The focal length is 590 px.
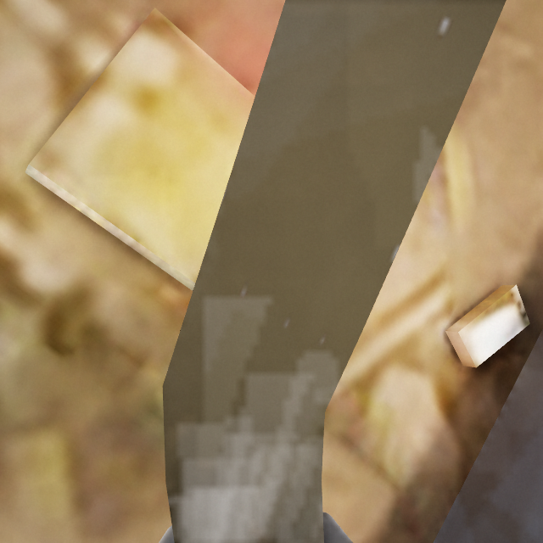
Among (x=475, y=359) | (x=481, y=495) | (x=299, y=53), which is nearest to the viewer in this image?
(x=299, y=53)

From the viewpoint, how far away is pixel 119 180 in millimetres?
178

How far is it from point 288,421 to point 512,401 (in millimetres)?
179

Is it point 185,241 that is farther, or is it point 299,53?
point 185,241

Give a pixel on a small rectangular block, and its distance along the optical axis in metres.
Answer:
(475, 346), 0.254 metres

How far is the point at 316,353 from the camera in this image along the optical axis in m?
0.073

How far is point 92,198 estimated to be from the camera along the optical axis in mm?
174

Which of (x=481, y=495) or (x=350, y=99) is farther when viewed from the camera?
(x=481, y=495)

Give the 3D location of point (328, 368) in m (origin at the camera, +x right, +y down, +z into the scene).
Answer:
(0.007, 0.012, 0.074)

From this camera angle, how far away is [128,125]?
18.0 cm

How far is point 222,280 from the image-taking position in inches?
2.76

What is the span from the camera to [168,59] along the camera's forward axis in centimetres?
18.6

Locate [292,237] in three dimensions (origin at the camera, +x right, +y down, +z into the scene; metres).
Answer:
(0.002, -0.004, 0.068)

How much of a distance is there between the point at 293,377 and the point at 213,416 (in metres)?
0.012

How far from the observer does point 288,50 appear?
0.201 feet

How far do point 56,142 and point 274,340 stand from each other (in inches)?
4.87

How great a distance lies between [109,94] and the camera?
0.177 meters
